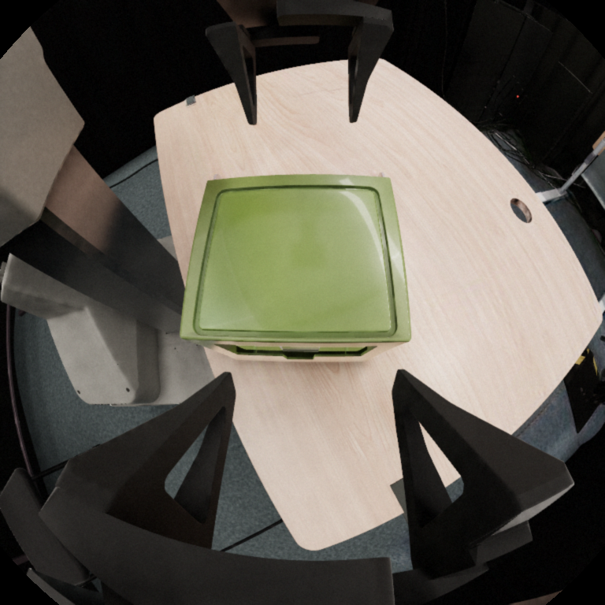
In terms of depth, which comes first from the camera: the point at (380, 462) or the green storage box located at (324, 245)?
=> The green storage box located at (324, 245).
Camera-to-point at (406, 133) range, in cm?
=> 37.0 cm.
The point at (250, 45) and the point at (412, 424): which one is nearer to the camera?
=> The point at (412, 424).
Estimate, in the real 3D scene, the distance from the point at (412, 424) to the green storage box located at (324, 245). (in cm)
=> 11.4 cm.
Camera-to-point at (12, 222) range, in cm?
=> 13.7 cm.
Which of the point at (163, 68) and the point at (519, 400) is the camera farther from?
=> The point at (163, 68).
